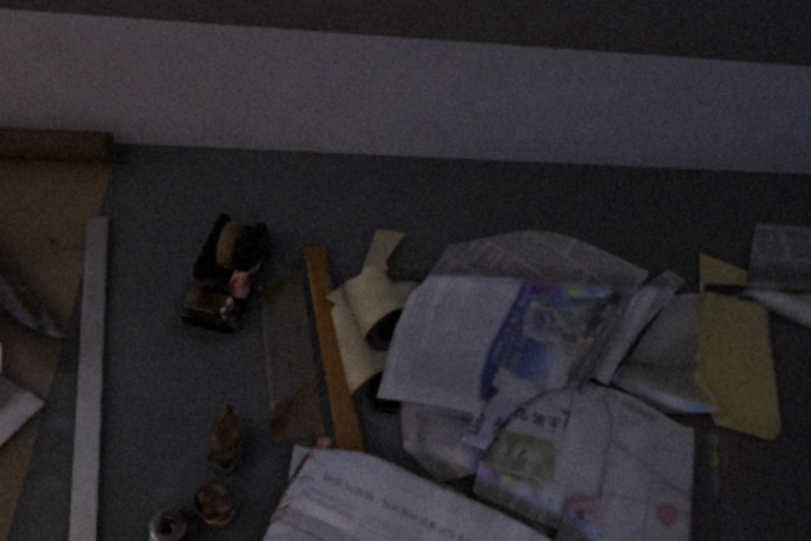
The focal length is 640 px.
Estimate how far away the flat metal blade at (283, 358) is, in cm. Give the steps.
Real size ≈ 5.5 cm
Opposite edges: (265, 361), (312, 355)
Size in the image = sqrt((312 - 265)^2 + (361 - 355)^2) = 47 px
Distance from the camera = focal length * real size / size in the image = 640 * 5.5 / 47 = 74.9 cm
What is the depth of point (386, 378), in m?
0.73
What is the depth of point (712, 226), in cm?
96.8
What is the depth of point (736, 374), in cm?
81.9
